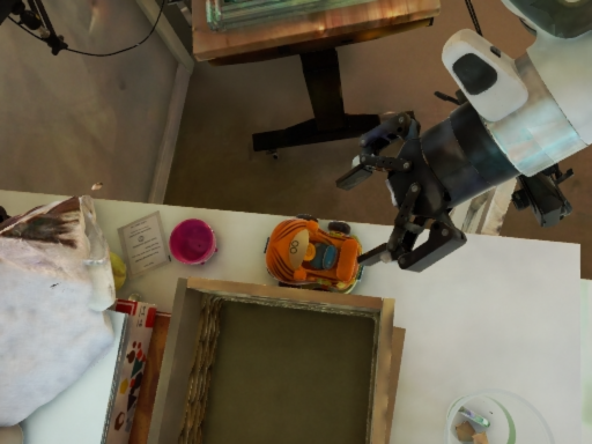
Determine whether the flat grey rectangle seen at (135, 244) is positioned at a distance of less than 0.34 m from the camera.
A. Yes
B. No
B.
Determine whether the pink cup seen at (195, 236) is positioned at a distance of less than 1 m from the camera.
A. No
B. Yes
B.
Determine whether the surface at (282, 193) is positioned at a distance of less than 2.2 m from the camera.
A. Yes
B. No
A.
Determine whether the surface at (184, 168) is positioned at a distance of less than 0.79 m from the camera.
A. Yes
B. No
B.
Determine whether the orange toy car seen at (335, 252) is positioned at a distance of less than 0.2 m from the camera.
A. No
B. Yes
A.
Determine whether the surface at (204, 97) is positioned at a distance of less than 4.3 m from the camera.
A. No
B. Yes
B.
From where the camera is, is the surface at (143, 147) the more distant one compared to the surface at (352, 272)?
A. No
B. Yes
B.
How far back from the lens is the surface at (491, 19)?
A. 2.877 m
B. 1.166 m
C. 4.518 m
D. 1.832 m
D.
